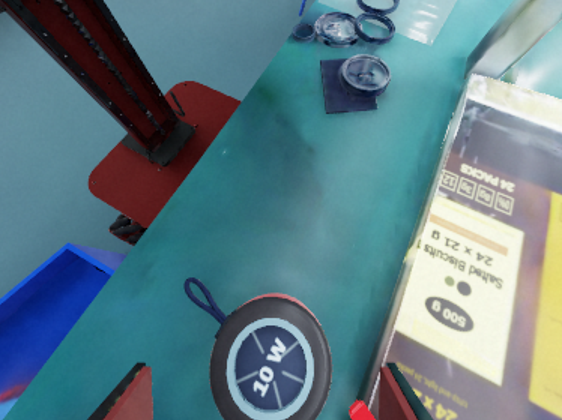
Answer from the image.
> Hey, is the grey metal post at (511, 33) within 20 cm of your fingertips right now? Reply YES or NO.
NO
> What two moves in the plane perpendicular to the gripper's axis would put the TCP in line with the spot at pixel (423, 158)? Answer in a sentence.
The gripper should go 17.9 cm to the right and 11.4 cm up.
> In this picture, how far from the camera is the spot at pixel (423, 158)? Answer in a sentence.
Relative to the camera, the spot at pixel (423, 158) sits at a depth of 28.9 cm.
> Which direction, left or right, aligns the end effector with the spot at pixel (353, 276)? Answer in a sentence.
The spot at pixel (353, 276) is positioned to the gripper's right.
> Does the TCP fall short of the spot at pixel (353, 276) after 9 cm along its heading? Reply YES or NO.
YES
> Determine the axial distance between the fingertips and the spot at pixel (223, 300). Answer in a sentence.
For the fingertips to be even with the spot at pixel (223, 300), the arm must advance 13.3 cm.
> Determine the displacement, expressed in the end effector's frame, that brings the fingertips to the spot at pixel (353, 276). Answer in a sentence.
Go 7.9 cm to the right, 1.1 cm down and 14.1 cm forward.
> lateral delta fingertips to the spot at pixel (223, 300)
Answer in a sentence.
To line the gripper up with the spot at pixel (223, 300), it needs to move 5.2 cm to the left.
